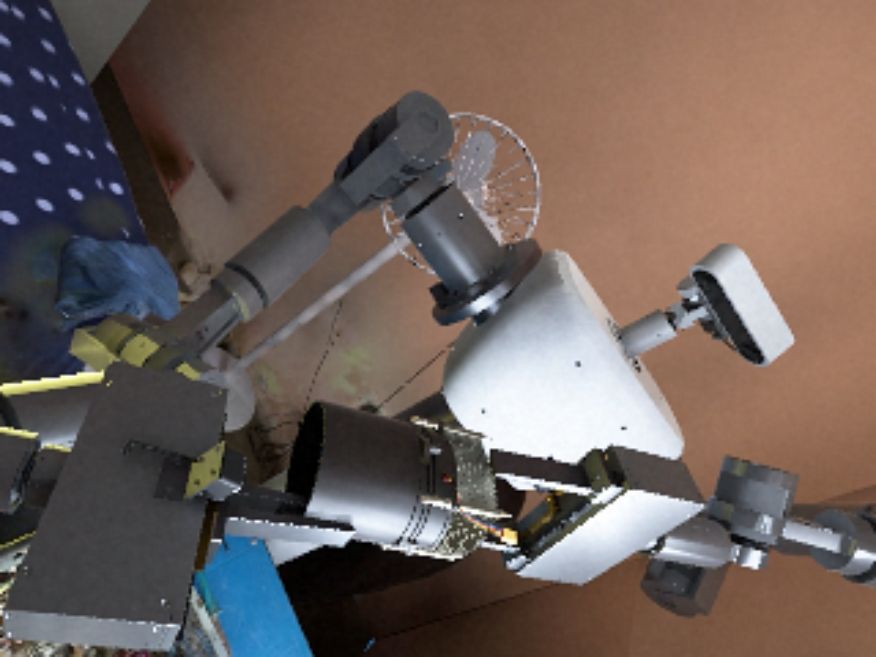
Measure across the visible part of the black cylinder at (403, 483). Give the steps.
Actual size ~ 17.1 cm
Opposite edges: (290, 465), (497, 499)
Size in pixels = sqrt((497 - 290)**2 + (499 - 465)**2) = 210 px
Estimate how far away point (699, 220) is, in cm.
139.4
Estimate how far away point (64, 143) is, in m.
1.280
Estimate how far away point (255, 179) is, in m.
2.106
